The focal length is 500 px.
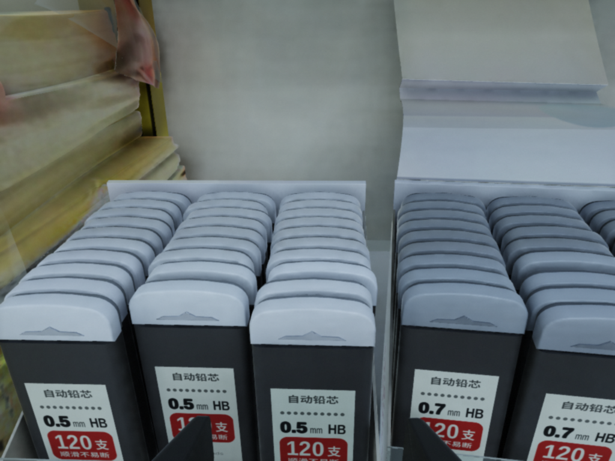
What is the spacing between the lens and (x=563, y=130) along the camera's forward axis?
220 millimetres

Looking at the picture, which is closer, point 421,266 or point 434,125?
point 421,266

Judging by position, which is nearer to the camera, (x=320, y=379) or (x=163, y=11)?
(x=320, y=379)

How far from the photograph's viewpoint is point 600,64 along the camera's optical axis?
27.1cm

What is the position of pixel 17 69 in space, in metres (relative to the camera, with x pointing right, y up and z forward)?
(-0.125, 0.069, 0.216)

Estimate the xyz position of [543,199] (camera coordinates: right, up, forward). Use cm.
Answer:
(9.1, 1.2, 19.3)

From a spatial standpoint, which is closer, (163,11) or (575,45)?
(575,45)

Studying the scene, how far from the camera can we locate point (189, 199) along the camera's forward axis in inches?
8.23

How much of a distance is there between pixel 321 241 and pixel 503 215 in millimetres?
73

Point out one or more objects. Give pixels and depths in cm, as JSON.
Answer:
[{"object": "pencil lead case", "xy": [324, 392], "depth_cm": 13.8}, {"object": "stacked notebooks", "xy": [72, 167], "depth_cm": 24.0}]

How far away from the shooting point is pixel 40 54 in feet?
0.775

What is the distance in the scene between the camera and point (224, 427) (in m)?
0.157

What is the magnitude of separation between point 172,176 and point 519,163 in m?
0.224

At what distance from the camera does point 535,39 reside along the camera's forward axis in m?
0.280

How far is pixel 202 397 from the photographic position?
0.152 m

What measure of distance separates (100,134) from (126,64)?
0.049m

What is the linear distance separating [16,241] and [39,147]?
0.177 ft

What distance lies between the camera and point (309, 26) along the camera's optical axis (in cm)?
35.6
